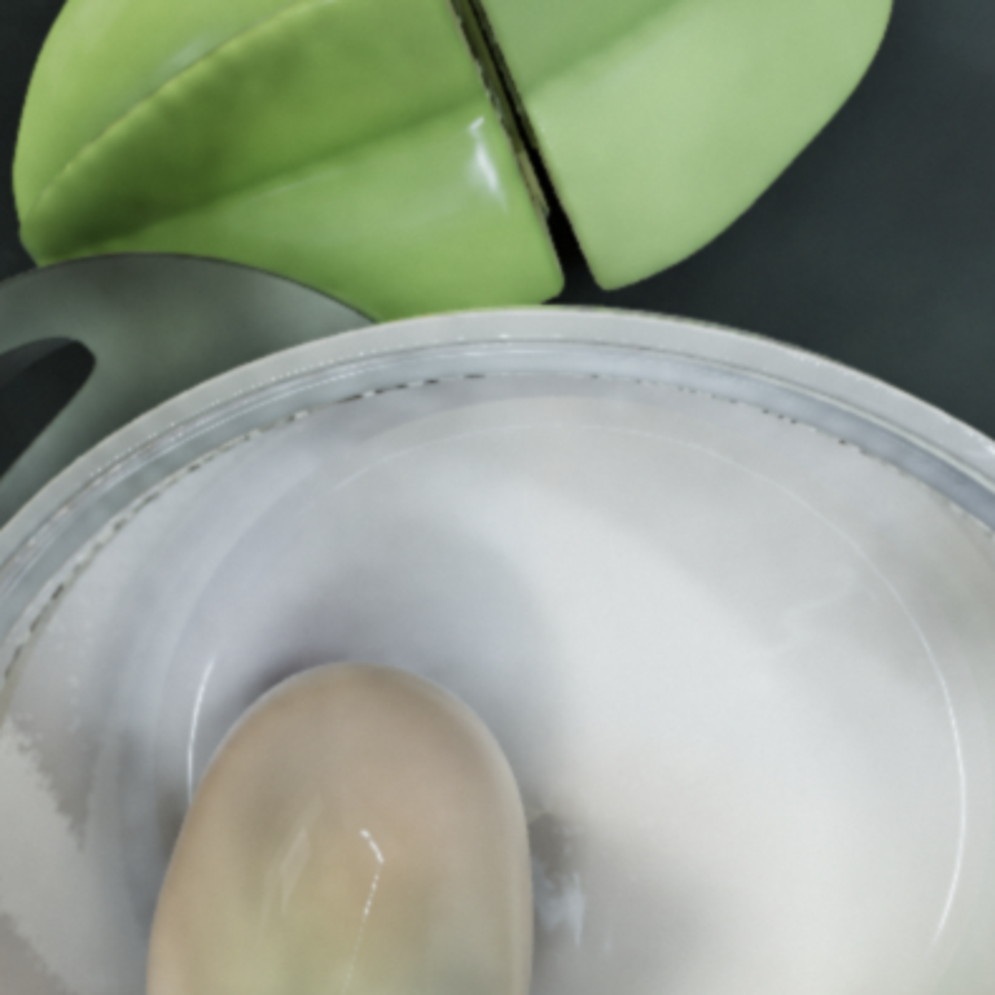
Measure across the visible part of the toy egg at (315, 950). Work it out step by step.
Real size ≈ 3.9 cm
Endpoints: (151, 924), (528, 986)
Apparent size = sqrt((528 - 151)^2 + (986 - 924)^2) = 382 px
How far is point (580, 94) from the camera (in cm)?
10.6
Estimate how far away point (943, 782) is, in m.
0.148
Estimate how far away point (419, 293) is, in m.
0.116
